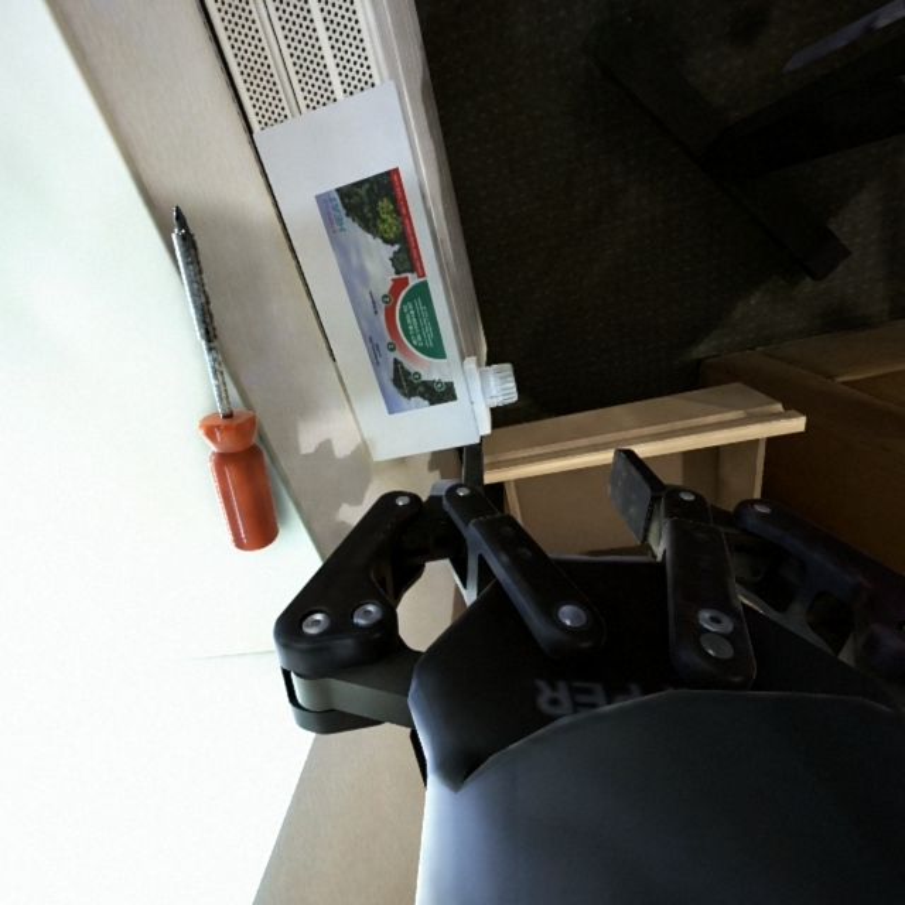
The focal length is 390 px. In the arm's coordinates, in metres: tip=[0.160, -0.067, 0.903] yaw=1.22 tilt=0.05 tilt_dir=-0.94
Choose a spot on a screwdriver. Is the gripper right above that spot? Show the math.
Screwdriver: pixel (232, 471)
Going straight down, the gripper lands at: (500, 293)
Offset right in the image ≈ -0.167 m
Offset up in the image ≈ -0.027 m
Image right, in the arm's axes = (cos(yaw), sin(yaw)) = (cos(1.22), sin(1.22)) = (0.344, 0.939)
Image up, in the arm's axes = (-sin(yaw), cos(yaw)) = (-0.939, 0.344)
Move = offset right × image right + offset up × image up = -0.167 × (0.344, 0.939) + (-0.027) × (-0.939, 0.344) = (-0.032, -0.166) m
New position = tip + move = (0.160, -0.067) + (-0.032, -0.166) = (0.128, -0.233) m
Length of the move = √((-0.032)² + (-0.166)²) = 0.169 m
Lined up (within 0.02 m)? 0.169 ≥ 0.02, so no
